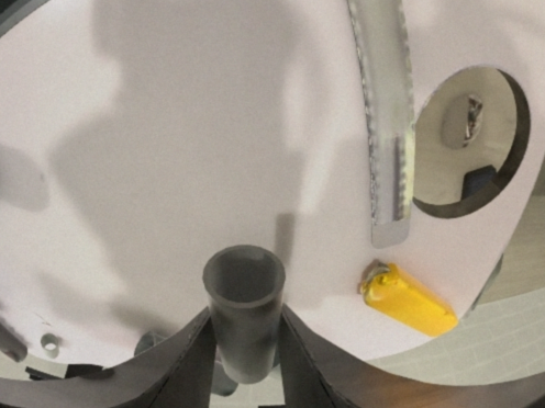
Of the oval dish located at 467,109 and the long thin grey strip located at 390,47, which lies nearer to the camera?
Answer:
long thin grey strip
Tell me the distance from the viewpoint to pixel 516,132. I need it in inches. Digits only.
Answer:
4.5
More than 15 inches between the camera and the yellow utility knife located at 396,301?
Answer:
no
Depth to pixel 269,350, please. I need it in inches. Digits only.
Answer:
4.1
